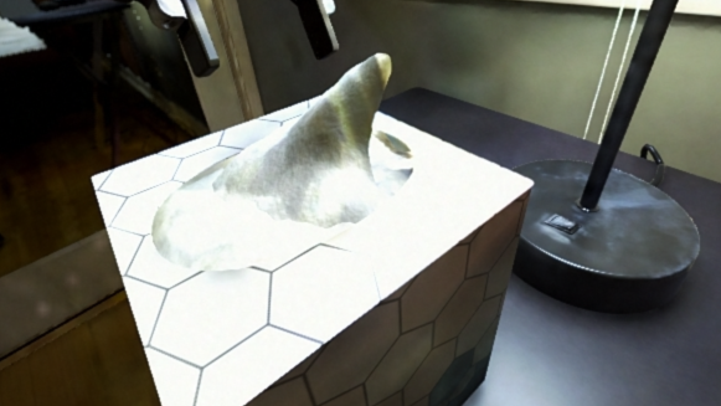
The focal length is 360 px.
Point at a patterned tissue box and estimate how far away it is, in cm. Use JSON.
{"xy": [300, 359], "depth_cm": 7.0}
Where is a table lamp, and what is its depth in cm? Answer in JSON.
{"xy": [614, 260], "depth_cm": 20.1}
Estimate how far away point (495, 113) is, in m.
0.43
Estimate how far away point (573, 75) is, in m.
0.45
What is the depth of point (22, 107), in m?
0.77
